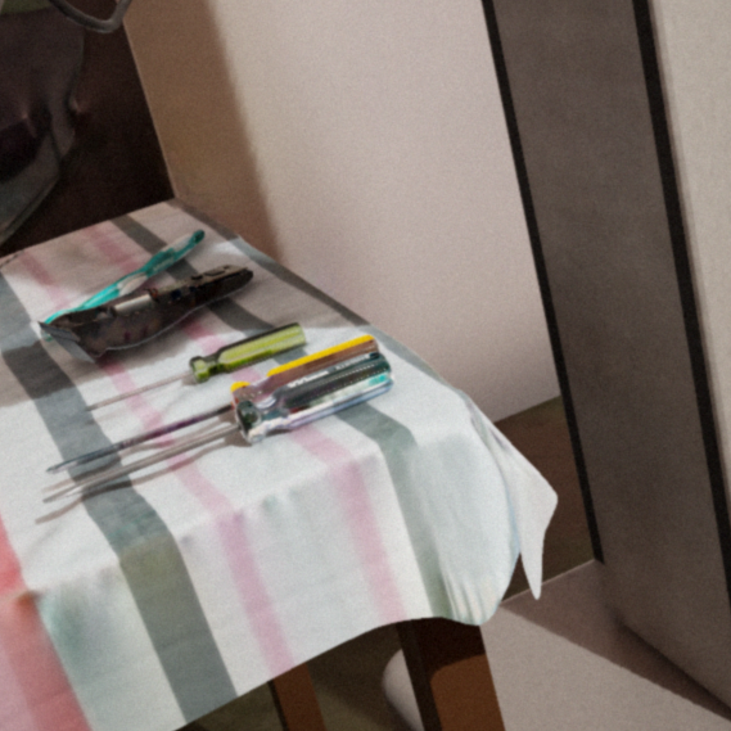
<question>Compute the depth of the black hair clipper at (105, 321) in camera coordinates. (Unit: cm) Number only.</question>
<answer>84.0</answer>
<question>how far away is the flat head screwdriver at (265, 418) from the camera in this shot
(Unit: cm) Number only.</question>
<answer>67.9</answer>
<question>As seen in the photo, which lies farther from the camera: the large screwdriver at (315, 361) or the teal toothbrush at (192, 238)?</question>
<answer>teal toothbrush</answer>
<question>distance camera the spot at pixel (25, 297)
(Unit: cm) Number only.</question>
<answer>102.6</answer>
